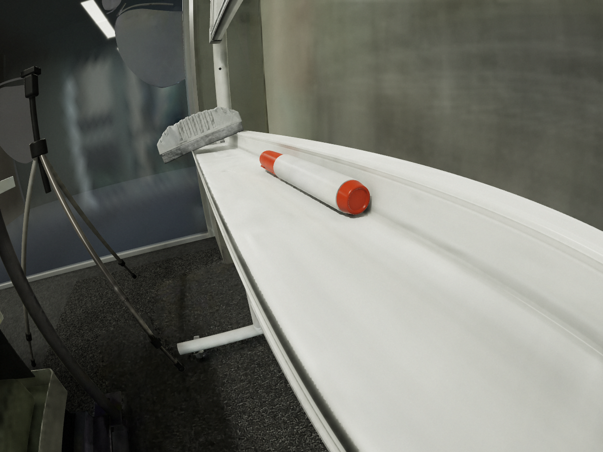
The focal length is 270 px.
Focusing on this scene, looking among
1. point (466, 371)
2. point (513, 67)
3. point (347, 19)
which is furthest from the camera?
point (347, 19)

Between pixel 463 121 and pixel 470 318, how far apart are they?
390 millimetres

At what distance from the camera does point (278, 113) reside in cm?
102.9

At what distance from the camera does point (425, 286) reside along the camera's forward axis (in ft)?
0.254

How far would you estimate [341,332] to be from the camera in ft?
0.205

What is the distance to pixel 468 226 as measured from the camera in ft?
0.268

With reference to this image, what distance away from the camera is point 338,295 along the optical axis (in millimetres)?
76

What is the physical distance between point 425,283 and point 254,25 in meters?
1.285

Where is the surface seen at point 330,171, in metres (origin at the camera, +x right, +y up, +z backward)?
(0.016, 0.030, -0.144)

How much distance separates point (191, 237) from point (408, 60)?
1.527 meters

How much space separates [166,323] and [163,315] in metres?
0.058

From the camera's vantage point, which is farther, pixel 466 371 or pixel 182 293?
pixel 182 293

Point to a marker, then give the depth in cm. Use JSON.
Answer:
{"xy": [331, 188], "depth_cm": 13.1}

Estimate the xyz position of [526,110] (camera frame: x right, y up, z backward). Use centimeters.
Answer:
(29.3, 14.9, -23.7)

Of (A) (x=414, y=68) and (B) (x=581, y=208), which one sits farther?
(A) (x=414, y=68)

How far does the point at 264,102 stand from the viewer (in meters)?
1.113

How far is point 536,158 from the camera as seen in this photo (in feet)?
0.801

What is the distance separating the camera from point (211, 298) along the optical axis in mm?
1083
